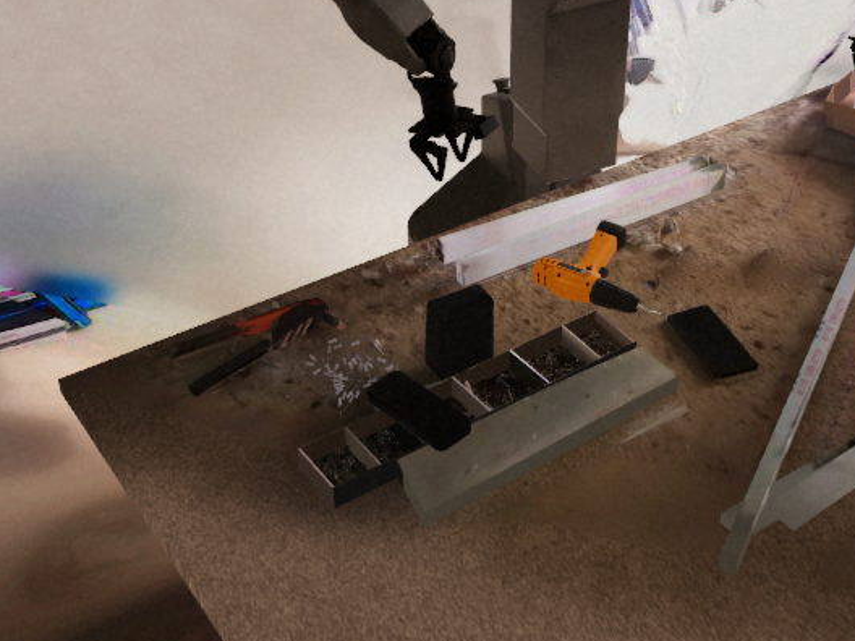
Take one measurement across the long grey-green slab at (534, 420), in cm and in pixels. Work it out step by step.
Actual span ≈ 10.5 cm
Opposite edges: (523, 398), (555, 458)
Span in the image = √((555 − 523)² + (458 − 398)²) = 68 px
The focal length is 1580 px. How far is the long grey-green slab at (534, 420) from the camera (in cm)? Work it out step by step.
Distance = focal length × actual span ÷ span in the image = 1580 × 10.5 ÷ 68 = 244.0 cm
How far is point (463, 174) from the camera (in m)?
3.567
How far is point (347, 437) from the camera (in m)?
2.355
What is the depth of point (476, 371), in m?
2.459
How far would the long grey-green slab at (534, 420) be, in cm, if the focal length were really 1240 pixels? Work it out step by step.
Distance = focal length × actual span ÷ span in the image = 1240 × 10.5 ÷ 68 = 191.5 cm
